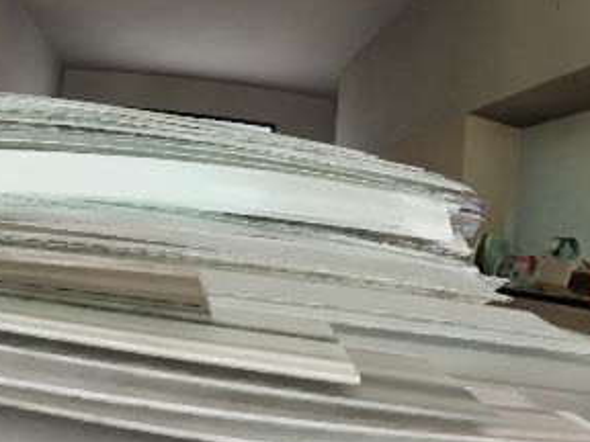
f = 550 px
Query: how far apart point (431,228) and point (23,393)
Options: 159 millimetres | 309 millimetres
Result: 309 millimetres
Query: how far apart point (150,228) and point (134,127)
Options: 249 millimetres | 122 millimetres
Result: 122 millimetres
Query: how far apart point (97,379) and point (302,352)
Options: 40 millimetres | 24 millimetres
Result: 24 millimetres
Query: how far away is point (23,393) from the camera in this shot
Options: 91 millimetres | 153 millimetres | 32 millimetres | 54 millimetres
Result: 54 millimetres
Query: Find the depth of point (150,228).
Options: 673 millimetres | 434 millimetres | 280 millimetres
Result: 280 millimetres
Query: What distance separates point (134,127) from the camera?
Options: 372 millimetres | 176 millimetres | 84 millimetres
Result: 372 millimetres
